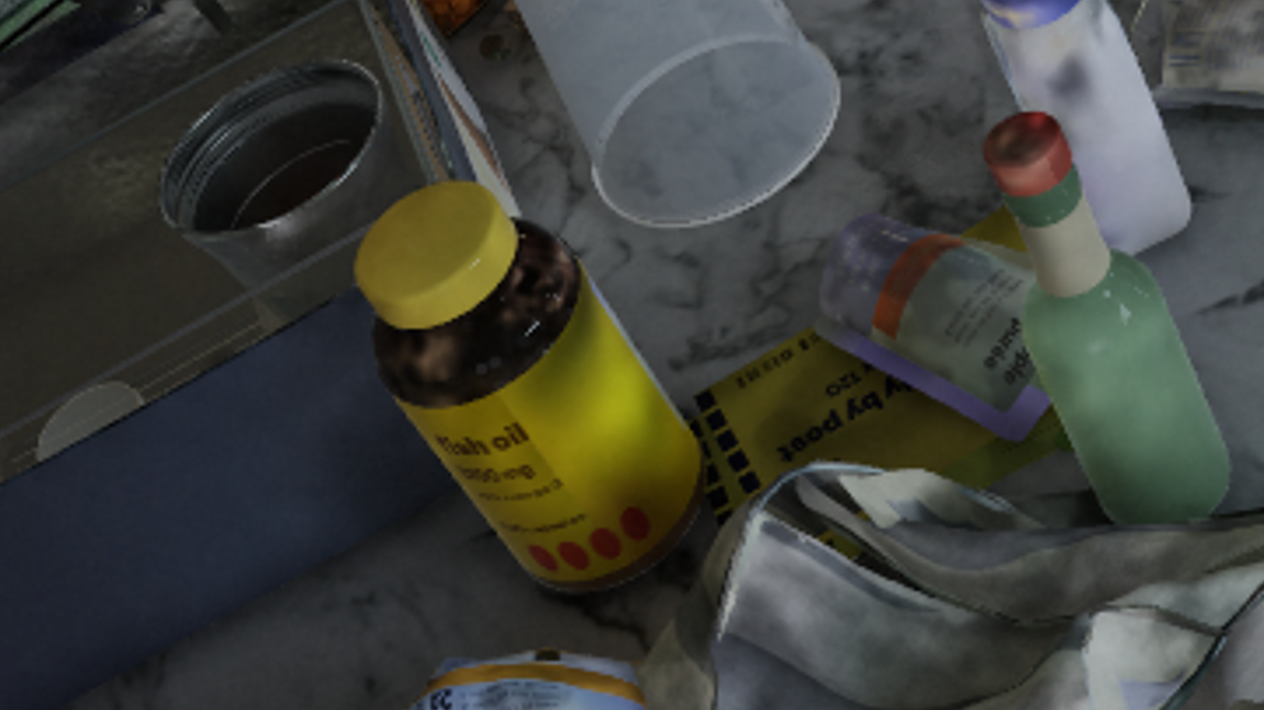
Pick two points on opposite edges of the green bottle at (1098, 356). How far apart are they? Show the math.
Real size ≈ 4.7 cm
Opposite edges: (1043, 382), (1172, 324)
Size in pixels = √((1172 − 1043)² + (382 − 324)²) = 141 px
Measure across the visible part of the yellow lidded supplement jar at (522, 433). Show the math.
Real size ≈ 7.9 cm
Opposite edges: (457, 478), (639, 353)
Size in pixels = √((639 − 457)² + (478 − 353)²) = 221 px
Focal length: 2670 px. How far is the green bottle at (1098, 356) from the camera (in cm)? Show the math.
Depth = focal length × real size / size in pixels = 2670 × 4.7 / 141 = 89.0 cm
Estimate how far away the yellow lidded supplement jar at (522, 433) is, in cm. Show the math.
Depth = focal length × real size / size in pixels = 2670 × 7.9 / 221 = 95.4 cm
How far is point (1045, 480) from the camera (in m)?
0.966
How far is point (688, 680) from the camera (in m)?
0.872
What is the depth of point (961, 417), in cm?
99.8
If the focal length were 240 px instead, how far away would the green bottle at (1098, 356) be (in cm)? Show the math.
Depth = focal length × real size / size in pixels = 240 × 4.7 / 141 = 8.0 cm
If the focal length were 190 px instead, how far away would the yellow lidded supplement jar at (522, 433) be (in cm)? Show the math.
Depth = focal length × real size / size in pixels = 190 × 7.9 / 221 = 6.8 cm
